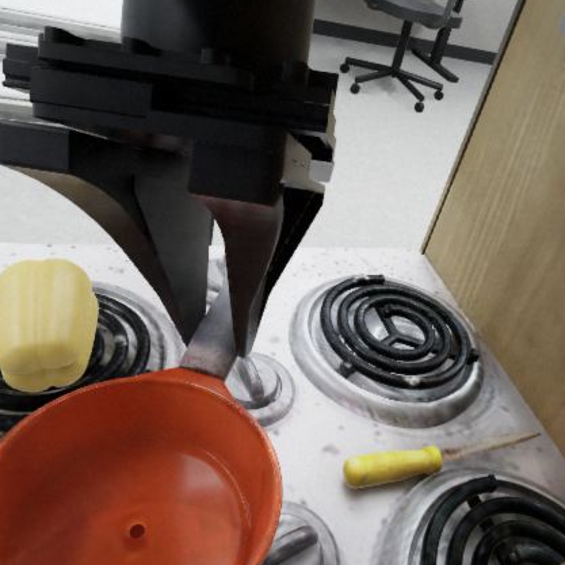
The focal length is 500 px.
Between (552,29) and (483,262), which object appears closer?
(552,29)

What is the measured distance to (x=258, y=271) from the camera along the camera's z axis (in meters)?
0.167

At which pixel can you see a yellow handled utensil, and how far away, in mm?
[381,473], 242 mm

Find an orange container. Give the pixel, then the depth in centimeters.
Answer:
(159, 506), 18.1 centimeters

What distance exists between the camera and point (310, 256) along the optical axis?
40.3cm

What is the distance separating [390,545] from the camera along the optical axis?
0.722 ft

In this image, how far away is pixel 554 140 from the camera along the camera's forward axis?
28.6 centimetres

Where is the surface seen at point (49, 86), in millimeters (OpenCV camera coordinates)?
(-53, -45, 122)

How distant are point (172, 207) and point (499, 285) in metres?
0.247

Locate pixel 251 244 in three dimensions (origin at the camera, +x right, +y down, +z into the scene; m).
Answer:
(-0.009, -0.011, 0.154)

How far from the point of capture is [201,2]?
133 millimetres

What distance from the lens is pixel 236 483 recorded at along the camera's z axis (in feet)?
0.628

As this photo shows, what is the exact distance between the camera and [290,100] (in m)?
0.117

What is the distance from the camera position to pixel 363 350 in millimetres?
301

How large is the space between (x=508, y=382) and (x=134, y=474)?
0.808ft

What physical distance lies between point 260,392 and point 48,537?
121 millimetres

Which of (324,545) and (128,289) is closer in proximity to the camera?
(324,545)

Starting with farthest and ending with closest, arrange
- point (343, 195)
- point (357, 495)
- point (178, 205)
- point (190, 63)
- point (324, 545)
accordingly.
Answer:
1. point (343, 195)
2. point (357, 495)
3. point (324, 545)
4. point (178, 205)
5. point (190, 63)

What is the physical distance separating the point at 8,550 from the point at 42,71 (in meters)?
0.141
